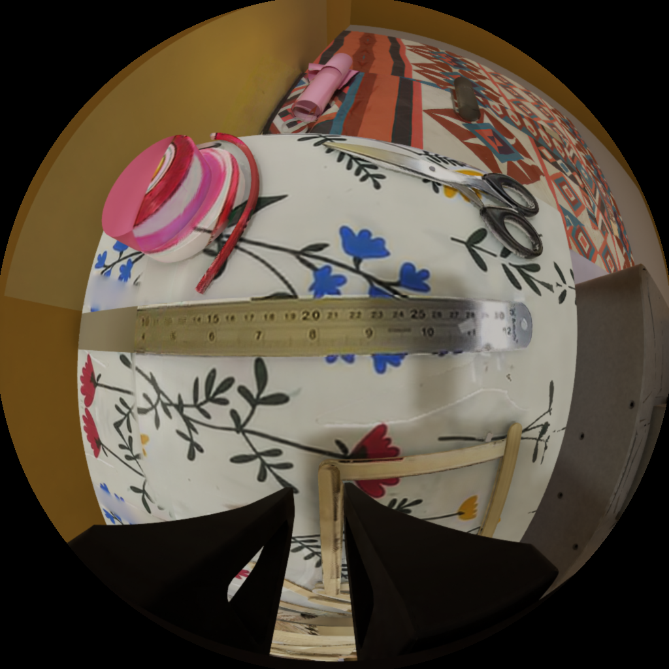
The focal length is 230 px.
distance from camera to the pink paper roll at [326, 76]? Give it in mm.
286 mm
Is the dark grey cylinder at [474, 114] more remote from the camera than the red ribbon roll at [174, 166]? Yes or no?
Yes
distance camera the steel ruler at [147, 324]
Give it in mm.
107 mm
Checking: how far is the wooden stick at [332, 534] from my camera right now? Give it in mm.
94 mm
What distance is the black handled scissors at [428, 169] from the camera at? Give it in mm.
111 mm
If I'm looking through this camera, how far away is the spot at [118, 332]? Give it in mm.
107 mm
